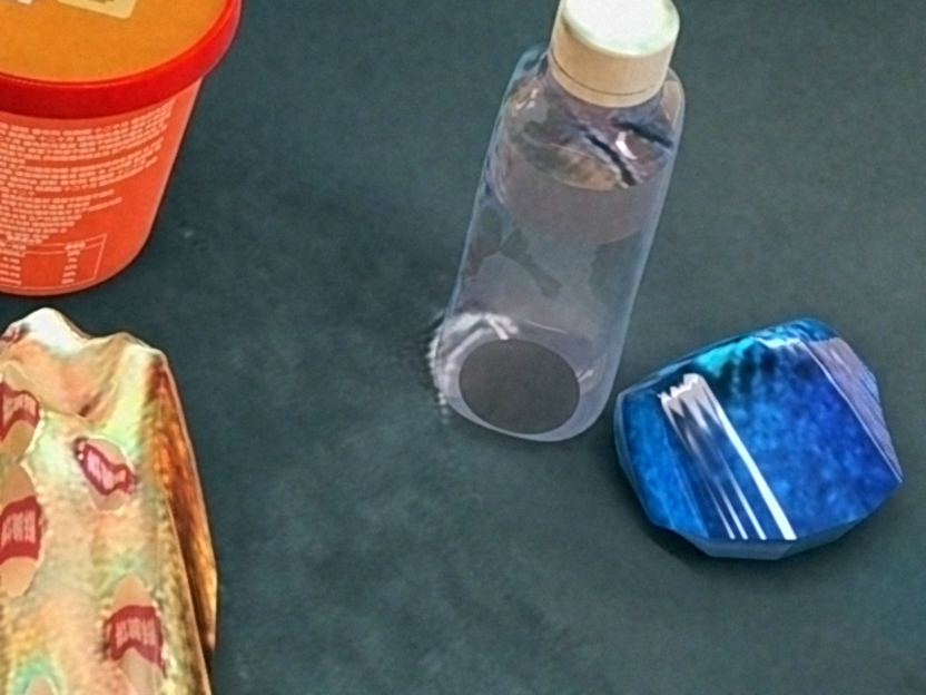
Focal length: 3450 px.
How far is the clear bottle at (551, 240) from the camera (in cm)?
109.2
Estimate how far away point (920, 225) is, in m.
1.248
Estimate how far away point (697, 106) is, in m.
1.270
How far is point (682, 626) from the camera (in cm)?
110.2
